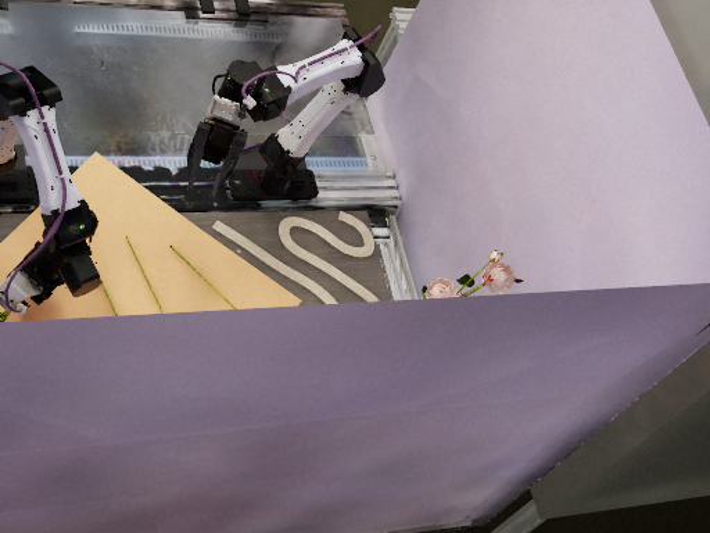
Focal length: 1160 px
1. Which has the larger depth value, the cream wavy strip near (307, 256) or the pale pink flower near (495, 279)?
the cream wavy strip
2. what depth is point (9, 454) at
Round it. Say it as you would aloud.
one hundred forty-seven centimetres
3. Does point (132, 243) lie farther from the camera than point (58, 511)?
yes
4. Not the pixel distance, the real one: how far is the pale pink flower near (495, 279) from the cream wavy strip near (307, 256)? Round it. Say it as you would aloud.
fifty-seven centimetres
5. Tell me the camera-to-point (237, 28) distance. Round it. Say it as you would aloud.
two hundred seventy-seven centimetres
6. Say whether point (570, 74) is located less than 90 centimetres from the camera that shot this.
no
